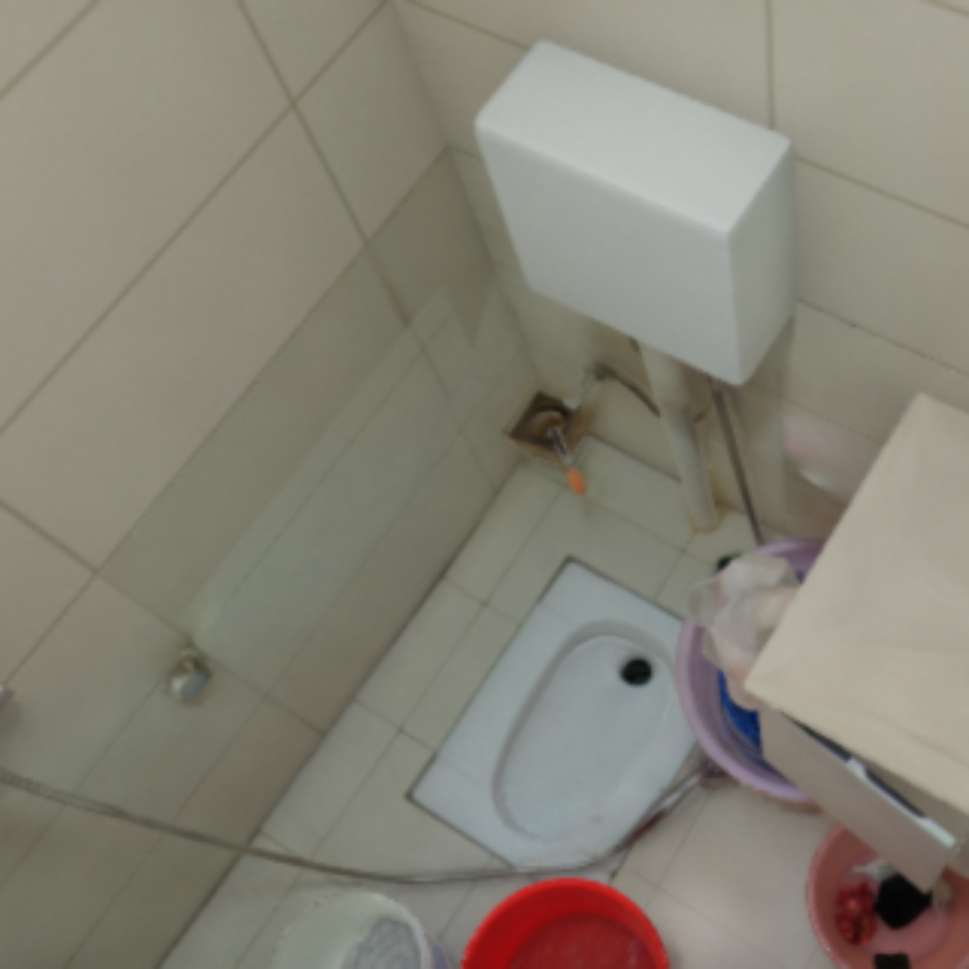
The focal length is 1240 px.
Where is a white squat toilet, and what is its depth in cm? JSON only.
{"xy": [537, 770], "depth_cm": 255.1}
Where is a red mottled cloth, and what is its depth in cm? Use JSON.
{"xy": [864, 928], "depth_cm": 218.5}
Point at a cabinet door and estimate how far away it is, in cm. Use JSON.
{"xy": [873, 810], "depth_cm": 175.0}
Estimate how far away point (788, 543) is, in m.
2.355
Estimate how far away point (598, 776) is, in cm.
253.5
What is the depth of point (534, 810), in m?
2.495
